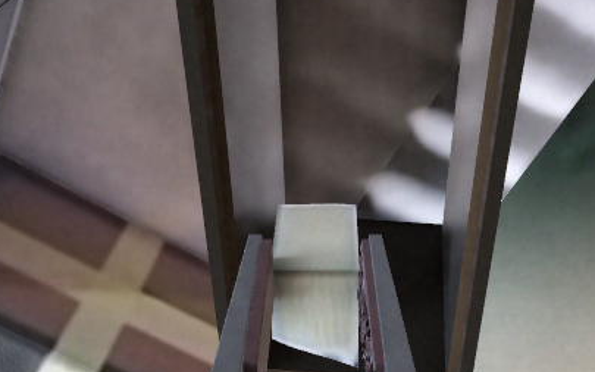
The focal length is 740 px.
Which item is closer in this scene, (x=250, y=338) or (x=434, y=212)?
(x=250, y=338)

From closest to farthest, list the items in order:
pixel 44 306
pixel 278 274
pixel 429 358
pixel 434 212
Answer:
pixel 278 274 < pixel 429 358 < pixel 44 306 < pixel 434 212

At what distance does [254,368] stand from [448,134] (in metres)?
0.270

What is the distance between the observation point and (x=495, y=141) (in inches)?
9.71

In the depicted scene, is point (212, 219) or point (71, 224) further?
point (71, 224)

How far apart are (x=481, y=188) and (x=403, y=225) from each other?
165 millimetres

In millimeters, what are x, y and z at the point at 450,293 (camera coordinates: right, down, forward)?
(70, 49, 339)

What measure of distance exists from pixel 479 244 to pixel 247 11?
128mm

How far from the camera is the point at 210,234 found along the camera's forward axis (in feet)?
0.947

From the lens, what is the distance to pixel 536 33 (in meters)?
0.360

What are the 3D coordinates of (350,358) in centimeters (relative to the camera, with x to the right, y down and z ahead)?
(1.5, 5.0, 21.5)

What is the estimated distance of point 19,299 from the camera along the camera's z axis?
388 millimetres

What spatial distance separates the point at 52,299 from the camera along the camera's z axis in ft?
1.305

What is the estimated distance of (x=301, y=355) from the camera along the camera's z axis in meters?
0.351

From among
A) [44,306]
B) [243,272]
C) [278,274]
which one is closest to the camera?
[243,272]

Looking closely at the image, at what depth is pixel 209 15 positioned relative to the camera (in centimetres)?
24.5

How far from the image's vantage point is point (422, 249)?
16.12 inches

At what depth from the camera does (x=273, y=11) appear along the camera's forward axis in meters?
0.353

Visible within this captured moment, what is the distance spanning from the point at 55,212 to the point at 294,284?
27.4 centimetres

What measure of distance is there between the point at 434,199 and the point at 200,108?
20.9 cm

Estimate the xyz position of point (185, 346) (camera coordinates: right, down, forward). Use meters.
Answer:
(-0.063, 0.090, 0.422)

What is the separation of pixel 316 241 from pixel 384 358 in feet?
0.222

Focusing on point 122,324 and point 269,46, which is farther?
point 122,324
